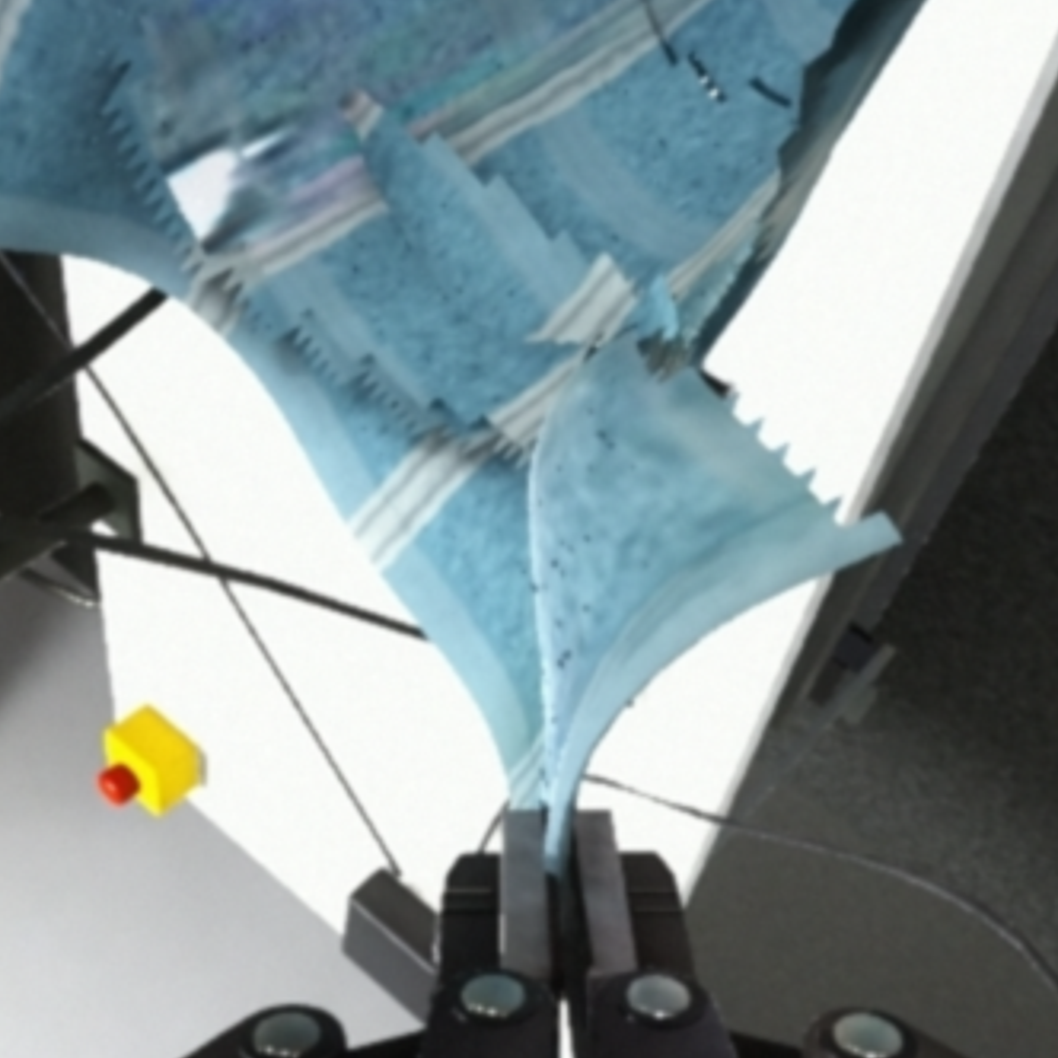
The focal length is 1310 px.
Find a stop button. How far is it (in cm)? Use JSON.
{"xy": [151, 740], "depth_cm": 134.9}
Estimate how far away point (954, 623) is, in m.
1.581
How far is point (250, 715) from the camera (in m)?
1.237
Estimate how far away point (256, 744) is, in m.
1.264
